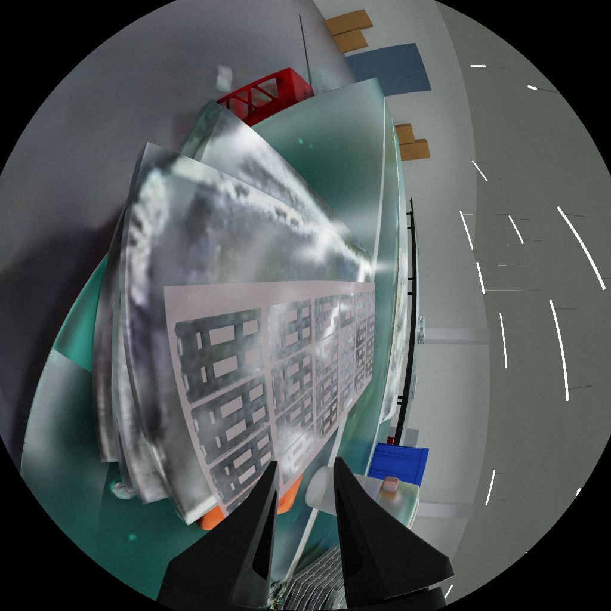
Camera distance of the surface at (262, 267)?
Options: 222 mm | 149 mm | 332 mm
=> 149 mm
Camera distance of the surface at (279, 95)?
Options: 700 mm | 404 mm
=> 700 mm
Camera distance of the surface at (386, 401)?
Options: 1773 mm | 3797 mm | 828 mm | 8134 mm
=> 828 mm
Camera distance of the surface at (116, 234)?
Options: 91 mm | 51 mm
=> 91 mm
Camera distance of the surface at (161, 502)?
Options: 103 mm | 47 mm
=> 103 mm
